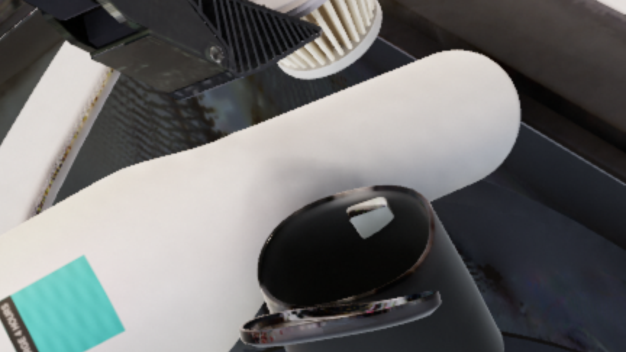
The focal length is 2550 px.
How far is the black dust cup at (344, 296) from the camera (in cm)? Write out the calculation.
True size: about 7.2 cm
Edge pixels: (263, 296), (480, 296)
Apparent size = 480 - 263 = 217 px
Depth = focal length * true size / apparent size = 2550 * 7.2 / 217 = 84.6 cm
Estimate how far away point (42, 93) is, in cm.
102.9
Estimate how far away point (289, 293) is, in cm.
84.5
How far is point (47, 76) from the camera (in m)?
1.04
